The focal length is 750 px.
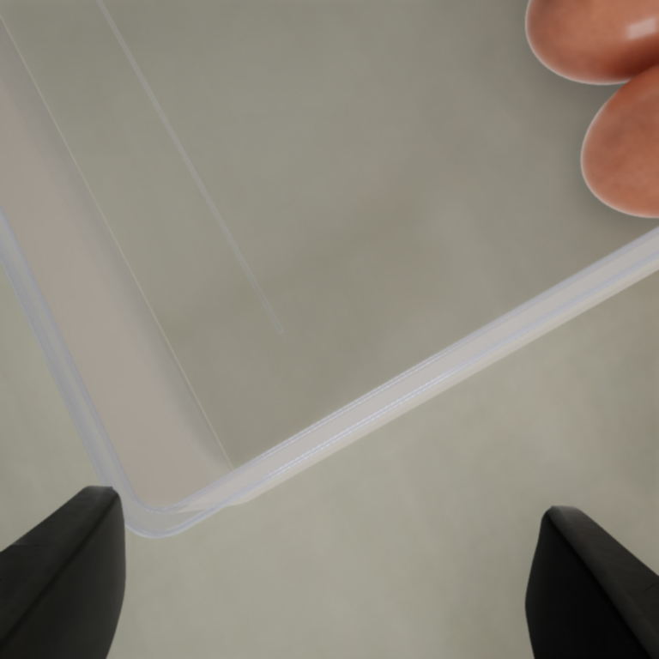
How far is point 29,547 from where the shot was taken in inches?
3.71

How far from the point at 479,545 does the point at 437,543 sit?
1.2 centimetres

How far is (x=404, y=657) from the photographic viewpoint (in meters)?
0.211

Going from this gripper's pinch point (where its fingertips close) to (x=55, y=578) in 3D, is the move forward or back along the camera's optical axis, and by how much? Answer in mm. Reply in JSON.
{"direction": "back", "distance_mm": 31}

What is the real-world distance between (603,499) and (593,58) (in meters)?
0.123

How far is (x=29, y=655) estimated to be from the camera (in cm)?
8.3

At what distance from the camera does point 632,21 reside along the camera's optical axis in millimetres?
195

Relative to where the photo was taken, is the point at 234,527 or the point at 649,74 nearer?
the point at 649,74

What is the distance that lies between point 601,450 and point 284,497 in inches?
3.69

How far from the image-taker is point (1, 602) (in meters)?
0.083

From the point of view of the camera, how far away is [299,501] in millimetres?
224

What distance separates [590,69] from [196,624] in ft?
0.639

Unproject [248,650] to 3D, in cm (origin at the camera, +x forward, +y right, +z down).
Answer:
(21.7, -2.4, 9.3)

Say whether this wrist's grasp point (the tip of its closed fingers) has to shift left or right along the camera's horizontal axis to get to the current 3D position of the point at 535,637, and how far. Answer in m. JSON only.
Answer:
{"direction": "right", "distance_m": 0.032}

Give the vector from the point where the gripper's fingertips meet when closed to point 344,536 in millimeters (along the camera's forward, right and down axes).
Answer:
(99, 5, 26)

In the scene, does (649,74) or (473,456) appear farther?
(473,456)

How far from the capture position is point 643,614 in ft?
0.277

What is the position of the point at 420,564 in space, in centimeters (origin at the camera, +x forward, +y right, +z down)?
(21.6, 2.6, 6.8)

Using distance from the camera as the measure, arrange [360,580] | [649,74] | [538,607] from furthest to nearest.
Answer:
[360,580] → [649,74] → [538,607]

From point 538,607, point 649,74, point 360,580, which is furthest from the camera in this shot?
point 360,580

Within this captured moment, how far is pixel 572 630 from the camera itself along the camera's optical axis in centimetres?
9.9

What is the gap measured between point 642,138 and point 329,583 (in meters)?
0.149

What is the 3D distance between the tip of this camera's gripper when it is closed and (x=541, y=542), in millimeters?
33

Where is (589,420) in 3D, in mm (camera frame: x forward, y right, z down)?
(218, 76, 26)

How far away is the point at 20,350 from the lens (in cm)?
24.5

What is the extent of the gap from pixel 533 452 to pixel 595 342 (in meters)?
0.038

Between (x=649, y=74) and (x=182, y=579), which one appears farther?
(x=182, y=579)
